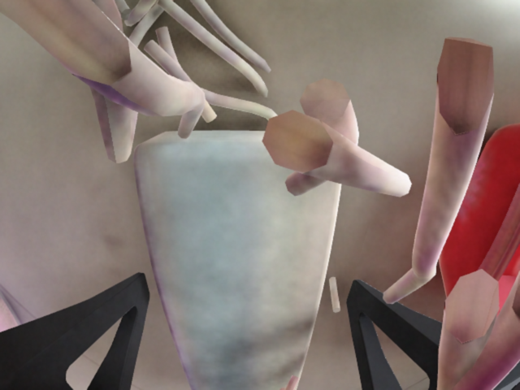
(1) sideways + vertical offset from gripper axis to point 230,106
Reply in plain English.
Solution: To line the gripper up with point 230,106 in its own frame, it should move 0.2 inches to the left and 2.8 inches up.
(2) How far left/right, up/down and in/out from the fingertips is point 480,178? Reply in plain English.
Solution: Head 4.5 inches to the right, 1.8 inches up and 0.4 inches forward.
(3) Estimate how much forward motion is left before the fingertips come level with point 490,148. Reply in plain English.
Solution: 0.5 inches in the pointing direction.
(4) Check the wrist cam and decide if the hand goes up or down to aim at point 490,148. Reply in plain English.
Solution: That's a move up.
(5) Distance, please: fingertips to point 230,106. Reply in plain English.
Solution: Around 2.9 inches to point 230,106.
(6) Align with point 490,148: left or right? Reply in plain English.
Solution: From what I can see, right.
